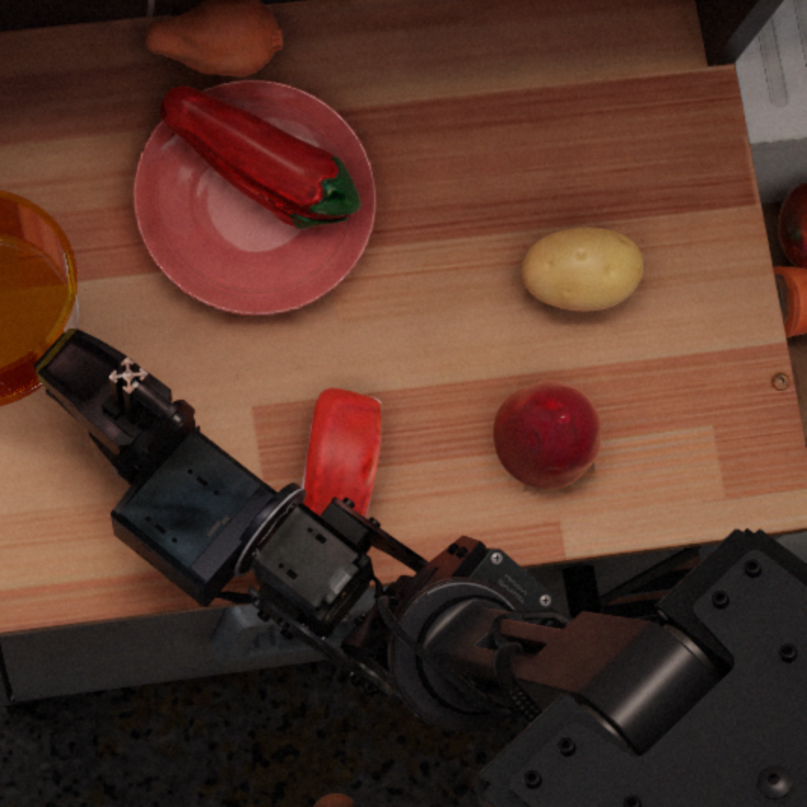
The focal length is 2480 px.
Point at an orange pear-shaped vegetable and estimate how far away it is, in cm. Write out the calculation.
Pixel: (214, 26)
Edge pixels: (174, 59), (275, 18)
Apparent size = √((275 - 174)² + (59 - 18)²) = 109 px
Physical size ≈ 4.4 cm
Depth = focal length · physical size / apparent size = 2480 · 4.4 / 109 = 100.1 cm
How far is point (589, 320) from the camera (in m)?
1.007
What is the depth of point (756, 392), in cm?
100.8
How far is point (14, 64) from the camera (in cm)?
100.6
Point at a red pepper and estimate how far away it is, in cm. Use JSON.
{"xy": [324, 220], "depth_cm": 98.7}
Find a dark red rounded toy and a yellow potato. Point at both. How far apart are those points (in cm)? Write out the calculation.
Dark red rounded toy: at (542, 439), depth ≈ 95.1 cm
Yellow potato: at (592, 261), depth ≈ 97.8 cm
Offset in the image plane ≈ 7.3 cm
Depth offset = 97.8 - 95.1 = 2.7 cm
Straight-line distance = √(offset in the image plane² + depth offset²) = √(7.3² + 2.7²) = 7.8 cm
